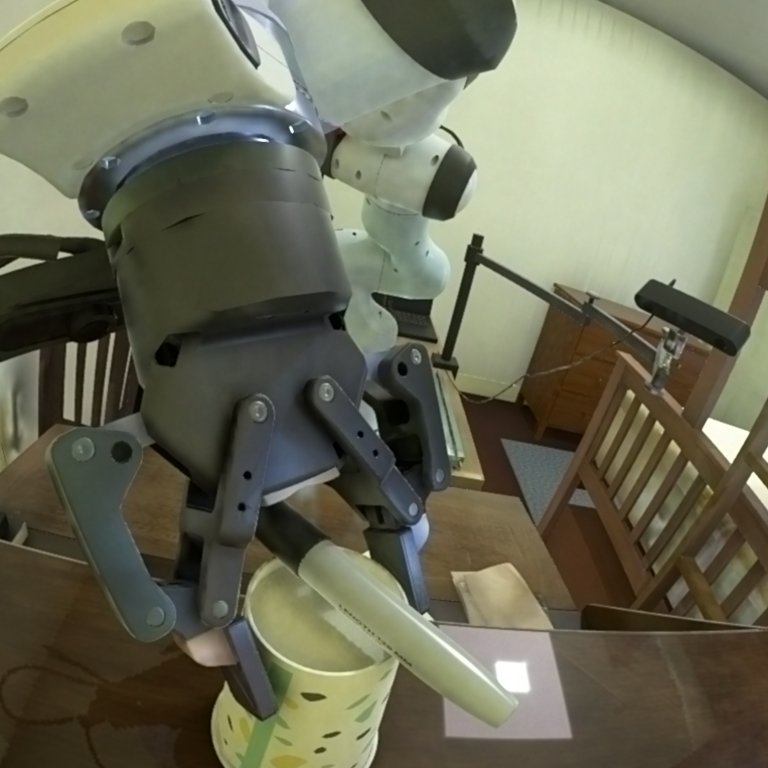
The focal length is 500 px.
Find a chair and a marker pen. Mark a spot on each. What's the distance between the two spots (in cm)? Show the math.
Chair: at (56, 364), depth ≈ 115.0 cm
Marker pen: at (342, 574), depth ≈ 16.1 cm
Gap across the image ≈ 74.6 cm
Depth gap = 115.0 - 16.1 = 98.9 cm
Straight-line distance = sqrt(gap across the image^2 + depth gap^2) = sqrt(74.6^2 + 98.9^2) = 123.9 cm
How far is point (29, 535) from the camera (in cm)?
61.8
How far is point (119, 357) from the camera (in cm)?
110.7
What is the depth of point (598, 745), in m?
0.235
